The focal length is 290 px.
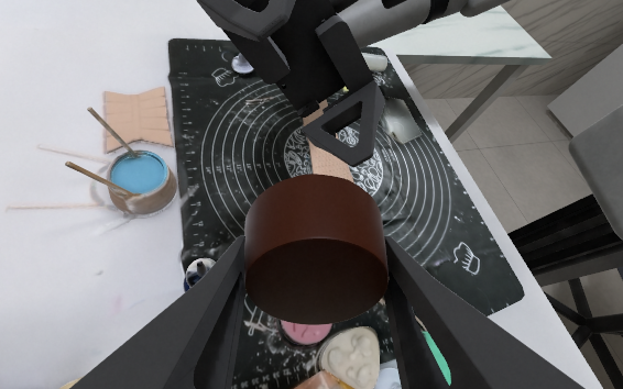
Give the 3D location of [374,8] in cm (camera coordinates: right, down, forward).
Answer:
(7.3, -21.7, 33.9)

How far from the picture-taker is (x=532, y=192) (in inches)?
62.78

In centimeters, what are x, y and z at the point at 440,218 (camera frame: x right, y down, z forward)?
(17.7, 3.2, 41.2)

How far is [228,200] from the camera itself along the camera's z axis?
34.9 centimetres

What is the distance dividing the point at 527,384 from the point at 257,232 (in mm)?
85

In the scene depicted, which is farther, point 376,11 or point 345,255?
point 376,11

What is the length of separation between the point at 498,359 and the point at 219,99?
0.44 metres

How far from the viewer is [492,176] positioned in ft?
5.21

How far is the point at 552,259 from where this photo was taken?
1.837ft

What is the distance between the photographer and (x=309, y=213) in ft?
0.34

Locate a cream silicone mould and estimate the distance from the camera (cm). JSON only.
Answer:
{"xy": [350, 352], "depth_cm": 28.9}

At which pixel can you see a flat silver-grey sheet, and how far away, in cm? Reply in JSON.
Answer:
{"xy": [397, 122], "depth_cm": 48.1}

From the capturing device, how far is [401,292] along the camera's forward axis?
119 mm

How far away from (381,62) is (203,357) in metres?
0.54

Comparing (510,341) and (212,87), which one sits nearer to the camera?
(510,341)

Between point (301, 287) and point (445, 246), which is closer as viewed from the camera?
point (301, 287)

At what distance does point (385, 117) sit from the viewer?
0.48 m

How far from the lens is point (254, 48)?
19.3cm

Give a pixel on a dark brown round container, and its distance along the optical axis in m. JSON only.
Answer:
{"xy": [299, 275], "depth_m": 0.109}

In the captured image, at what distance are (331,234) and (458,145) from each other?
5.798 ft
